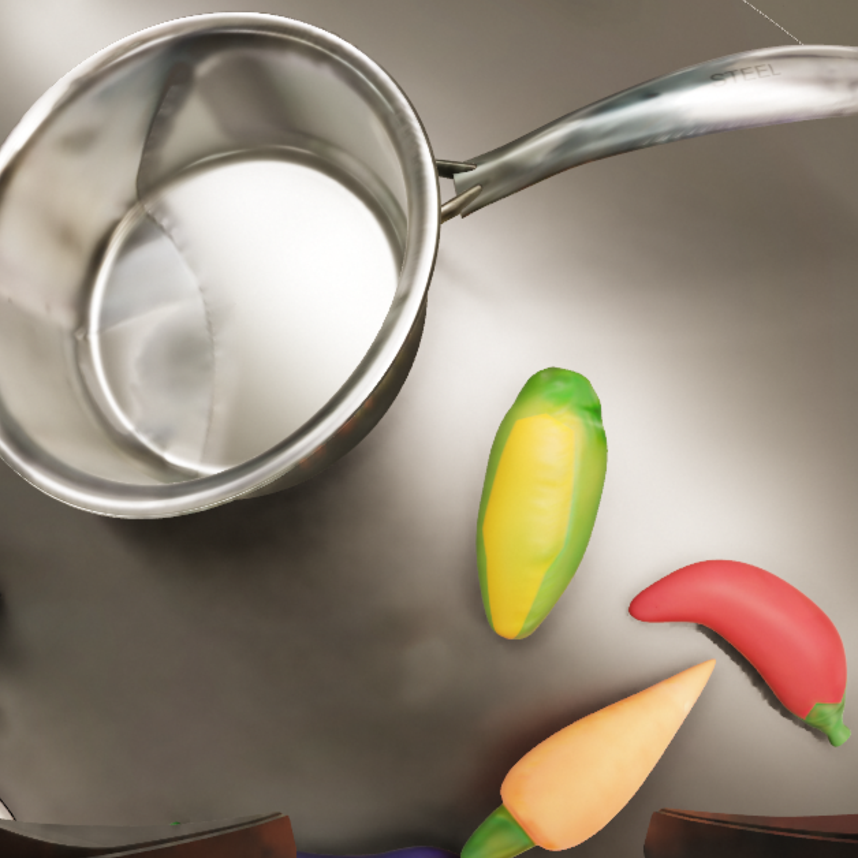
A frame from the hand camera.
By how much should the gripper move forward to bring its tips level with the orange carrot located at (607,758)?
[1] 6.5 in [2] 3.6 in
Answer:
[2] 3.6 in
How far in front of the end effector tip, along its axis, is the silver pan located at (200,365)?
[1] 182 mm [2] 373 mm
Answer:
[1] 182 mm
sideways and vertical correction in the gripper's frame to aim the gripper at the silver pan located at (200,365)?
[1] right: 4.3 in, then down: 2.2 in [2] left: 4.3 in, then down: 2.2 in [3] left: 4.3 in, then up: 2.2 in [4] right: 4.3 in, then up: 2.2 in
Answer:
[3] left: 4.3 in, then up: 2.2 in
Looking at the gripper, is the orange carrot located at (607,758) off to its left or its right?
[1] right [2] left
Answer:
[1] right
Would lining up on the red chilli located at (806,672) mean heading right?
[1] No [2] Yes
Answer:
[2] Yes
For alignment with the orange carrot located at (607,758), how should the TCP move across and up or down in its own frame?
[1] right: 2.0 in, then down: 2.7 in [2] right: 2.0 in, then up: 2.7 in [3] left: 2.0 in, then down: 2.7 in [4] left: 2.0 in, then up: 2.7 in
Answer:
[1] right: 2.0 in, then down: 2.7 in
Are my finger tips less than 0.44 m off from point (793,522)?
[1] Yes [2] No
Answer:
[1] Yes
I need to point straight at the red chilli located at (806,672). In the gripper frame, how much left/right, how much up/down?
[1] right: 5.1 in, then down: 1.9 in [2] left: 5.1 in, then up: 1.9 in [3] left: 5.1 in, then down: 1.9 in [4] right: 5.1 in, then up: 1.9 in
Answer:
[1] right: 5.1 in, then down: 1.9 in
